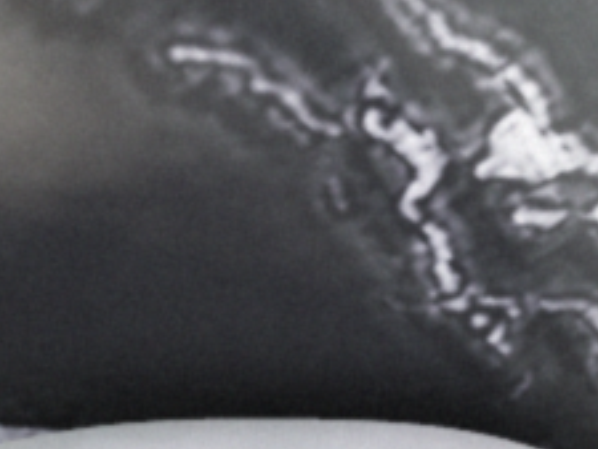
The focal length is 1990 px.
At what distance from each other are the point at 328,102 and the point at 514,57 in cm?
1.9

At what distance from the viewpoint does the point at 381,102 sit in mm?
199

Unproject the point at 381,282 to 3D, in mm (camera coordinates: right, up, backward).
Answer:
(9, -6, -213)

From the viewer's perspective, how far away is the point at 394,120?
20.0 centimetres

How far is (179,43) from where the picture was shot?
19.4cm

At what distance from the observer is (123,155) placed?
202 mm

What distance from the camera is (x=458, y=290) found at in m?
0.214

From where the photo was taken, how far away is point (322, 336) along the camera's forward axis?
0.217 metres

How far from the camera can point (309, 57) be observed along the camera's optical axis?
0.195 metres

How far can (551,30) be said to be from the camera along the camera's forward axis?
194 mm

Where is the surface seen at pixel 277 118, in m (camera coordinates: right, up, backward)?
(-0.002, 0.011, -0.200)

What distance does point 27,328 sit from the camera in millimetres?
215

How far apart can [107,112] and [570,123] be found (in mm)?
47

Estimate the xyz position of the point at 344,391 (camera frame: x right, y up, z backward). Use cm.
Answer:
(0.5, -1.9, -22.3)
